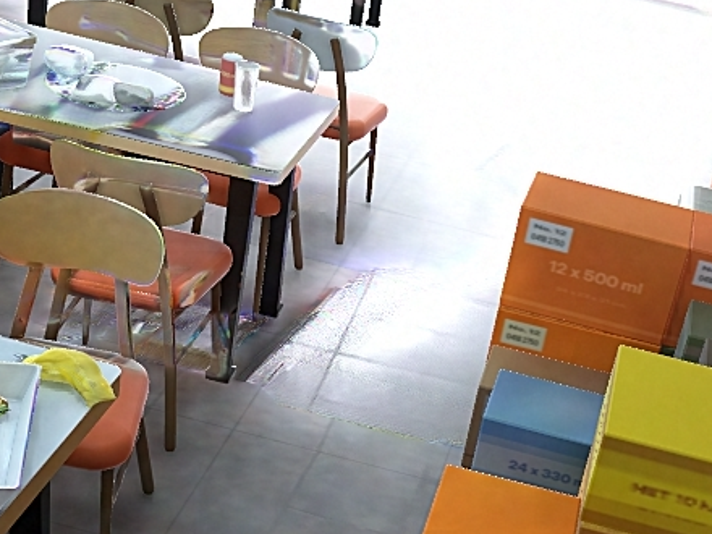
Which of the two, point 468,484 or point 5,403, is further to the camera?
point 5,403

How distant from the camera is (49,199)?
3182 mm

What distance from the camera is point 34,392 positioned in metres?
2.417

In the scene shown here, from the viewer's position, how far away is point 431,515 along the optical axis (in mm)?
2124

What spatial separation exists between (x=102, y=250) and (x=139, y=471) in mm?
618

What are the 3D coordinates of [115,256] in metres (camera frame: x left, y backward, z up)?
(0.551, -3.203, 0.020)

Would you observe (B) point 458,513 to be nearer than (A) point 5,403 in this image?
Yes

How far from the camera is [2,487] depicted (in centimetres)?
215.2

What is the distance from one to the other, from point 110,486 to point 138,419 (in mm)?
163

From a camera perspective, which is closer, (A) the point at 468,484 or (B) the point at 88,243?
(A) the point at 468,484

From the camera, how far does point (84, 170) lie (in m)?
3.465

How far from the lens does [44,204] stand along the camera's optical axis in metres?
3.183

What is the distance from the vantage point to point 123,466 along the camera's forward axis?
3.211 meters

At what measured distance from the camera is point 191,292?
3669 mm

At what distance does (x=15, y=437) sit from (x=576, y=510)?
0.974 m

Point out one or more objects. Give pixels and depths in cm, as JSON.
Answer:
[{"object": "chair", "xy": [104, 230], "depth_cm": 319.8}, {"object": "yellow cloth", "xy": [73, 368], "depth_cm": 255.2}]

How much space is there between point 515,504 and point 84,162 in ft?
5.552

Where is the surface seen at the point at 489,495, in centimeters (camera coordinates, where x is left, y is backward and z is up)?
(-21.8, -219.6, -37.5)
